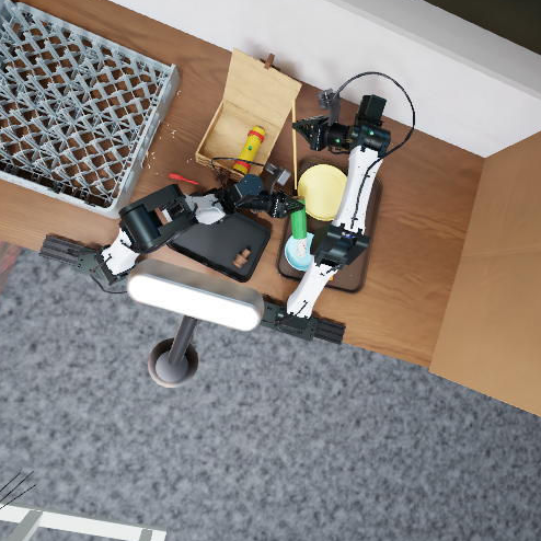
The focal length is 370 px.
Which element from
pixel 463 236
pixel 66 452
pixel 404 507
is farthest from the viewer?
pixel 404 507

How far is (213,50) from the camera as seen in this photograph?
3.808 feet

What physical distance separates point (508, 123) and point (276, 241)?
0.80 meters

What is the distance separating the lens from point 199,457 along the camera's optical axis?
185.1 centimetres

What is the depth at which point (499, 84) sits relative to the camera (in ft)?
3.10

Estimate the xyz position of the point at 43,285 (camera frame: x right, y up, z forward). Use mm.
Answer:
(-1034, -62, 1764)

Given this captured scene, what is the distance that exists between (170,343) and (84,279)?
67.26 inches

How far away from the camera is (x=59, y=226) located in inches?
42.34

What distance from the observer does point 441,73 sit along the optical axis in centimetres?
97.2

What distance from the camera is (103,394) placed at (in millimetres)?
1792

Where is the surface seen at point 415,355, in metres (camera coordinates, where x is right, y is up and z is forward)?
(0.482, -0.279, 1.236)

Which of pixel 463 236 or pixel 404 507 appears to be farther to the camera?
pixel 404 507

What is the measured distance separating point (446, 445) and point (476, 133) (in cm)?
168.0

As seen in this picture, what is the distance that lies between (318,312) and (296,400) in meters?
0.91

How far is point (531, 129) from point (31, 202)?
148.2 centimetres

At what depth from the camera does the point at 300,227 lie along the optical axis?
106.5cm

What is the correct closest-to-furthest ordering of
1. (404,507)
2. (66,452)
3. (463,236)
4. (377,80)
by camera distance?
(377,80) → (463,236) → (66,452) → (404,507)

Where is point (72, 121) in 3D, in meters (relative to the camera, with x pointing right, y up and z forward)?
(-0.561, 0.428, 1.066)

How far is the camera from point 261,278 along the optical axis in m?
1.16

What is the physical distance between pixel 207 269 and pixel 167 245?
0.453 feet

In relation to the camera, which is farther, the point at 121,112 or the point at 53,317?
the point at 53,317

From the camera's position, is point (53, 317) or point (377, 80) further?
point (53, 317)

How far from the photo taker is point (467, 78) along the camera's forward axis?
3.144 feet
